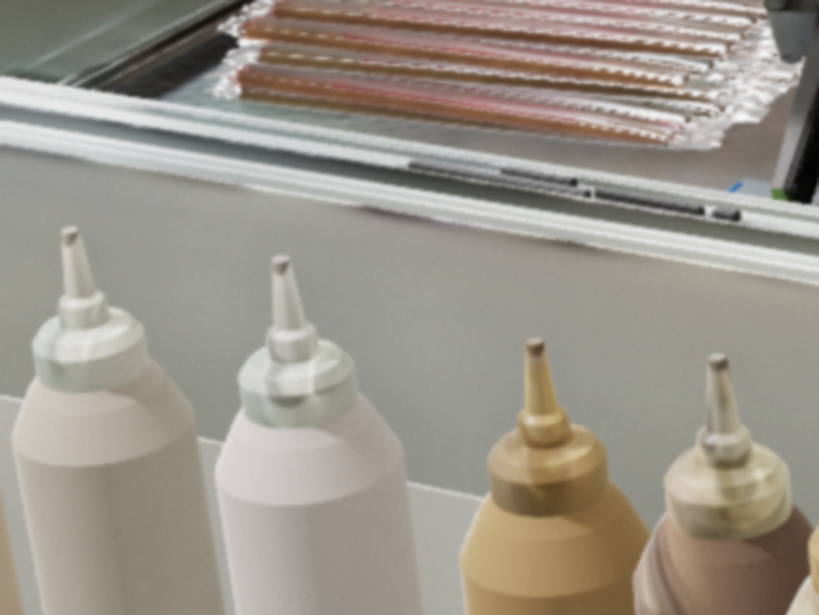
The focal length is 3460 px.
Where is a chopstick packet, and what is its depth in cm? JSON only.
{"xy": [407, 69], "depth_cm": 129.2}
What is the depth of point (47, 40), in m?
1.38
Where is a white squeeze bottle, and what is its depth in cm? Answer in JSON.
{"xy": [321, 493], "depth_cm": 100.8}
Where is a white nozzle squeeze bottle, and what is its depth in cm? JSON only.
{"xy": [132, 567], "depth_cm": 106.7}
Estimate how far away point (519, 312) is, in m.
1.02
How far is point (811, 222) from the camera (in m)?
1.02
